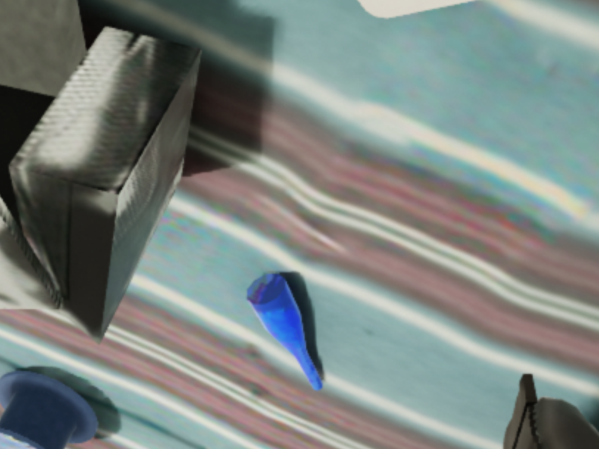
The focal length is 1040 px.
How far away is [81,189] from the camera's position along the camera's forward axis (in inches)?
5.96

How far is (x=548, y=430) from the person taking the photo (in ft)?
0.27

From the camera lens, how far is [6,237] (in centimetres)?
14.5

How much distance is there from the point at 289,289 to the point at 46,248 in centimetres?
6.2

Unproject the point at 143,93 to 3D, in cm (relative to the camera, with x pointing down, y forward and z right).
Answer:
(-2.1, 16.6, -2.5)

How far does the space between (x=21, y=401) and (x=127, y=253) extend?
114mm

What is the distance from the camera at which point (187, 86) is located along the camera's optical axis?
0.17 meters

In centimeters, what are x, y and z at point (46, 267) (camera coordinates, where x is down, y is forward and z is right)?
(0.7, 16.4, -4.1)

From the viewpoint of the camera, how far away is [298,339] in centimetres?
21.5

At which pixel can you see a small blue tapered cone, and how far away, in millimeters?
(268, 296), 206 millimeters

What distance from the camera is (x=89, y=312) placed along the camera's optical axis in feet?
0.55

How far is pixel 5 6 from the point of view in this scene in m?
0.17

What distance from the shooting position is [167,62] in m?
0.17
